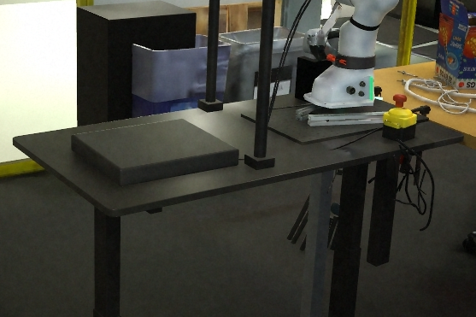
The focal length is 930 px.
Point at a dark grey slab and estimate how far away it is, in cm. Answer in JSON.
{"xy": [137, 153], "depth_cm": 238.4}
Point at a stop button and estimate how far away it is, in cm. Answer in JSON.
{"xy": [395, 127], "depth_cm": 268.0}
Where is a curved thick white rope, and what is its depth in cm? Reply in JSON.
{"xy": [416, 96], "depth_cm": 315.8}
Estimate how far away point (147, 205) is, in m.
2.200
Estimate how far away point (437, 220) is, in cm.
468.7
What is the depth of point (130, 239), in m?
4.332
